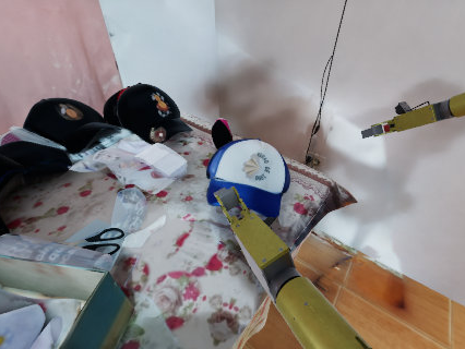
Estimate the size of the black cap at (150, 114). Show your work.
Real size ≈ 17.9 cm
Opposite edges: (128, 129), (173, 100)
Size in the image = √((173 − 128)² + (129 − 100)²) = 54 px
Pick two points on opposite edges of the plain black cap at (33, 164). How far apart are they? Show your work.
Real size ≈ 10.9 cm
Opposite edges: (27, 140), (39, 183)
Size in the image = √((39 − 27)² + (183 − 140)²) = 45 px
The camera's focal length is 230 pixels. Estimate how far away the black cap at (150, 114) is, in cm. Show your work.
Distance from the camera = focal length × real size ÷ size in the image = 230 × 17.9 ÷ 54 = 76.2 cm
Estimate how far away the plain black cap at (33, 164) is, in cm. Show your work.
Distance from the camera = focal length × real size ÷ size in the image = 230 × 10.9 ÷ 45 = 55.7 cm
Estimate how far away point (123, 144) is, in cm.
70.1
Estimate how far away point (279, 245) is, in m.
0.274
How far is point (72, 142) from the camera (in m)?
0.649
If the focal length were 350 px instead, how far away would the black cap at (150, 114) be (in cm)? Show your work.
Distance from the camera = focal length × real size ÷ size in the image = 350 × 17.9 ÷ 54 = 116.0 cm
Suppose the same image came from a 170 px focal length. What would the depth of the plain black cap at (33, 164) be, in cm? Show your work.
Distance from the camera = focal length × real size ÷ size in the image = 170 × 10.9 ÷ 45 = 41.2 cm
